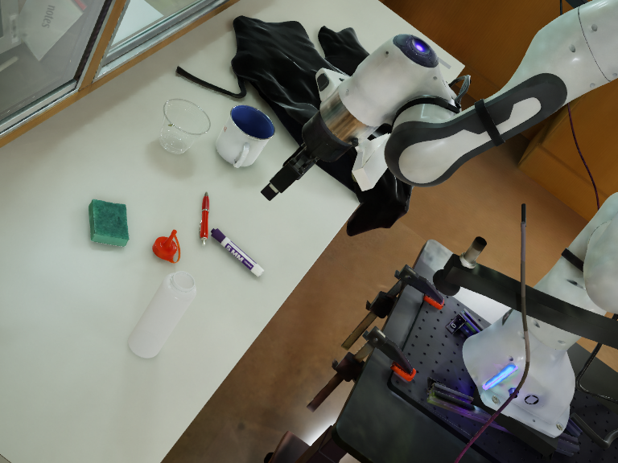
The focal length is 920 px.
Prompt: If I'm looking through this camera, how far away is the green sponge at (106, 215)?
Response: Close to 1.55 m.

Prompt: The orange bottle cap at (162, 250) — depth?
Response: I'd say 1.57 m.

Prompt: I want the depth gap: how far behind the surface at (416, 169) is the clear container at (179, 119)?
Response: That's about 0.53 m.

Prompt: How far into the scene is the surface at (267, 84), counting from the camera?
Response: I'd estimate 2.02 m.

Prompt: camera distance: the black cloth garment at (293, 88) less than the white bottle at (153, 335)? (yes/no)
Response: No.

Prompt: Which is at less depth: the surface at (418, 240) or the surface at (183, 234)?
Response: The surface at (183, 234) is nearer.

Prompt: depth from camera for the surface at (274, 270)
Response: Approximately 1.69 m.

